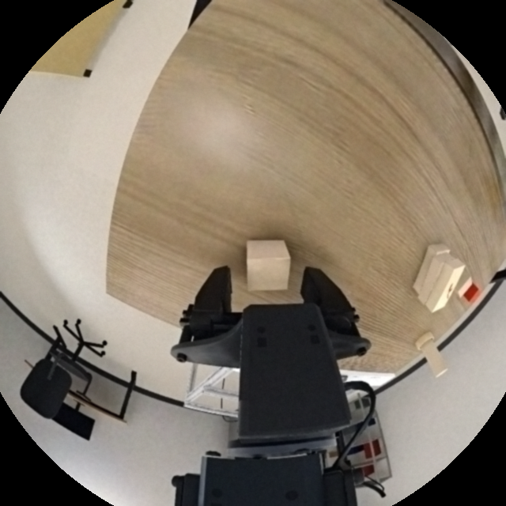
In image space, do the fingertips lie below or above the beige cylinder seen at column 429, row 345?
In the image, the fingertips are above the beige cylinder seen at column 429, row 345.
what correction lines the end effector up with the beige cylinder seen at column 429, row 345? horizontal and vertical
Slide 328 millimetres right and 188 millimetres down.
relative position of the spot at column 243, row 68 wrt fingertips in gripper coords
Move the gripper 16 millimetres left, 148 millimetres up and 28 millimetres forward.
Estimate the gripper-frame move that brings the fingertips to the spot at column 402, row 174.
In the end effector's own frame, reaching the spot at column 402, row 174 takes a move of 116 millimetres right, 82 millimetres up and 29 millimetres forward.
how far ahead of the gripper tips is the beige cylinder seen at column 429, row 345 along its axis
The beige cylinder seen at column 429, row 345: 10 millimetres.
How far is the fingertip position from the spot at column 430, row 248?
189 millimetres.
